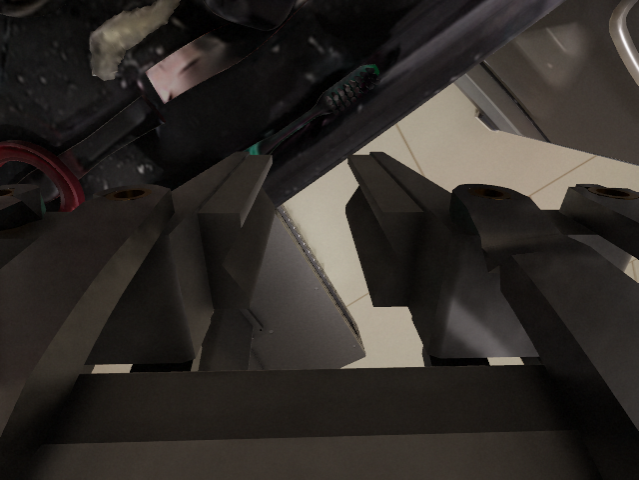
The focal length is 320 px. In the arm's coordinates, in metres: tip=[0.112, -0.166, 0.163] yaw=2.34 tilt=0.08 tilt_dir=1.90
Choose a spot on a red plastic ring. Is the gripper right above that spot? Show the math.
Red plastic ring: at (66, 191)
Going straight down, the gripper lands at: (299, 145)
Gap right in the image ≈ -0.134 m
Gap up in the image ≈ -0.026 m
Image right, in the arm's axes = (cos(yaw), sin(yaw)) = (cos(2.34), sin(2.34)) = (-0.696, 0.718)
Image up, in the arm's axes = (-sin(yaw), cos(yaw)) = (-0.718, -0.696)
Move = gap right · image right + gap up · image up = -0.134 · (-0.696, 0.718) + (-0.026) · (-0.718, -0.696) = (0.112, -0.078) m
Target = tip + move = (0.112, -0.166) + (0.112, -0.078) = (0.224, -0.244) m
Length of the move = √(0.112² + (-0.078)²) = 0.136 m
Lined up (within 0.02 m)? 0.136 ≥ 0.02, so no
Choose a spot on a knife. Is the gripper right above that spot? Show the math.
Knife: at (207, 51)
Going straight down, the gripper lands at: (299, 145)
Gap right in the image ≈ -0.047 m
Gap up in the image ≈ 0.044 m
Image right, in the arm's axes = (cos(yaw), sin(yaw)) = (cos(2.34), sin(2.34)) = (-0.696, 0.718)
Image up, in the arm's axes = (-sin(yaw), cos(yaw)) = (-0.718, -0.696)
Move = gap right · image right + gap up · image up = -0.047 · (-0.696, 0.718) + 0.044 · (-0.718, -0.696) = (0.001, -0.064) m
Target = tip + move = (0.112, -0.166) + (0.001, -0.064) = (0.113, -0.230) m
Length of the move = √(0.001² + (-0.064)²) = 0.064 m
Lined up (within 0.02 m)? 0.064 ≥ 0.02, so no
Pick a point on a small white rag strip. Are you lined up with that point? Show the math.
Small white rag strip: at (114, 40)
Going straight down, the gripper lands at: (299, 145)
Gap right in the image ≈ -0.090 m
Gap up in the image ≈ 0.048 m
Image right, in the arm's axes = (cos(yaw), sin(yaw)) = (cos(2.34), sin(2.34)) = (-0.696, 0.718)
Image up, in the arm's axes = (-sin(yaw), cos(yaw)) = (-0.718, -0.696)
Move = gap right · image right + gap up · image up = -0.090 · (-0.696, 0.718) + 0.048 · (-0.718, -0.696) = (0.028, -0.098) m
Target = tip + move = (0.112, -0.166) + (0.028, -0.098) = (0.140, -0.264) m
Length of the move = √(0.028² + (-0.098)²) = 0.102 m
Lined up (within 0.02 m)? 0.102 ≥ 0.02, so no
